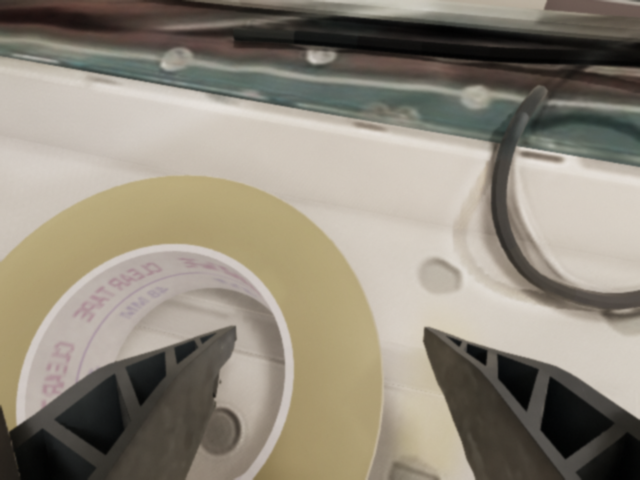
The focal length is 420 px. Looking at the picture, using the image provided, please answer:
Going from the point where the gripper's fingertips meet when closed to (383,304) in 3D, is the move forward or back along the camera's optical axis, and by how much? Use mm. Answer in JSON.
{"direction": "forward", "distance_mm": 59}

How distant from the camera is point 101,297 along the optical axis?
5.70 inches

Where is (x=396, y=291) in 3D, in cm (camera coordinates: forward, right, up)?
(17.9, 3.3, -2.2)

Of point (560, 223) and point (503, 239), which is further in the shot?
point (560, 223)

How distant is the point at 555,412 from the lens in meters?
0.078

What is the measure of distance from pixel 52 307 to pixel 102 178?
0.289 ft

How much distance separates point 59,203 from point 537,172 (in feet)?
0.704

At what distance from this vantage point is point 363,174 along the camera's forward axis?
0.187 meters

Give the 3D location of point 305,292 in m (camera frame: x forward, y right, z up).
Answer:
(0.130, -0.005, -0.016)

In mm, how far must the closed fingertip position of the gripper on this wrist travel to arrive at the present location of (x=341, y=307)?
12

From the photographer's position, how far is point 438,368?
0.348 feet

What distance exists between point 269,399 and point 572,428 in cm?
11.7

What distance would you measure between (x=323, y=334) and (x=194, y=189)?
0.066 meters

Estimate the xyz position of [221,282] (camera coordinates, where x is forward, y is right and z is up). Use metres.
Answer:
(0.170, -0.040, -0.017)

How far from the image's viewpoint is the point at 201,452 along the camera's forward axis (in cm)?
16.1

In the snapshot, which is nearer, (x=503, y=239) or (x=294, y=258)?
(x=294, y=258)

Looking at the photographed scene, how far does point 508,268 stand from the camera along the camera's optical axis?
0.595ft

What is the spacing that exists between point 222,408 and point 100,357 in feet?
0.167

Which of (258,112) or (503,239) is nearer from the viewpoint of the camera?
(503,239)

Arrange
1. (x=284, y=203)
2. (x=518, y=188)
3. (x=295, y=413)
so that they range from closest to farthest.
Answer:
(x=295, y=413) → (x=284, y=203) → (x=518, y=188)

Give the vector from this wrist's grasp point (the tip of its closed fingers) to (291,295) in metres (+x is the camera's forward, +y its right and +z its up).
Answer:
(0.011, -0.012, 0.009)

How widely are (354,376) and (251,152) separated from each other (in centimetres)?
11.4

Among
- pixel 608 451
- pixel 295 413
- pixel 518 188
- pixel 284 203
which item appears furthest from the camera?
pixel 518 188

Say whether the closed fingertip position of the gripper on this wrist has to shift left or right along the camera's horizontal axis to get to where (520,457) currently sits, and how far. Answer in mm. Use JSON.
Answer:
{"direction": "right", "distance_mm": 29}

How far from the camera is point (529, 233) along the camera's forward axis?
0.603 ft

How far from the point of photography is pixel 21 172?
0.201 meters

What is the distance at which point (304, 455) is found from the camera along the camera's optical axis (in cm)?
11.4
